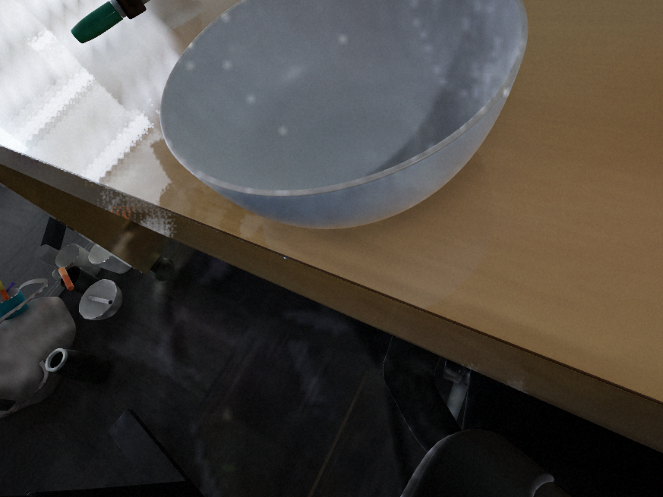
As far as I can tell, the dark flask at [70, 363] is 105 cm from the camera.
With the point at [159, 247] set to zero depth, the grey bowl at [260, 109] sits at -92 cm.
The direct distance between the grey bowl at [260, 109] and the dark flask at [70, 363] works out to 111 cm.
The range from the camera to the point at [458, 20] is 20 cm.
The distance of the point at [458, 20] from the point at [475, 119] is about 11 cm.
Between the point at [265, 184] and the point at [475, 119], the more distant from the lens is the point at [265, 184].
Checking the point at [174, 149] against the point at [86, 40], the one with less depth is the point at [174, 149].
